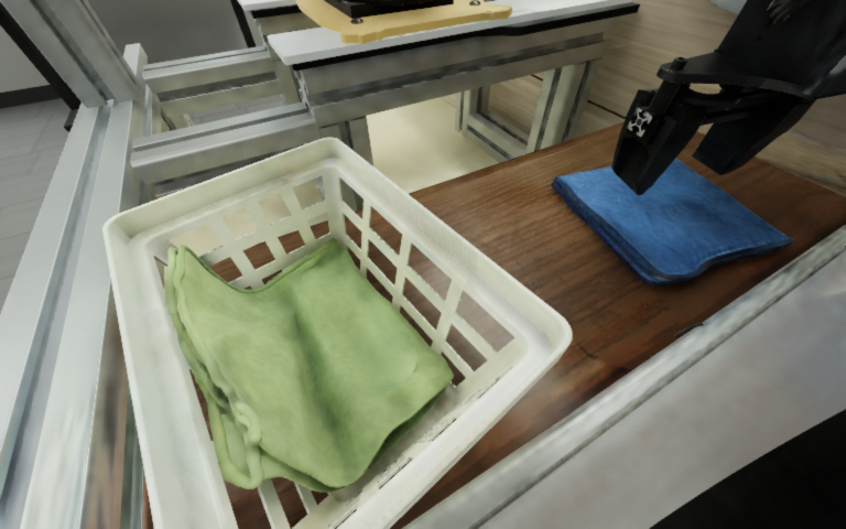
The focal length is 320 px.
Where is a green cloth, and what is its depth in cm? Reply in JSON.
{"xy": [327, 393], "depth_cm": 12.9}
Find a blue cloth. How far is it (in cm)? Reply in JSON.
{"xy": [670, 229], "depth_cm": 19.1}
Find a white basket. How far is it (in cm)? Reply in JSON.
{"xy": [169, 479], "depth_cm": 6.9}
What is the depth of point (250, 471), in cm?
7.6
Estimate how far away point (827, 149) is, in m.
0.225
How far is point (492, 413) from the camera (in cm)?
7.2
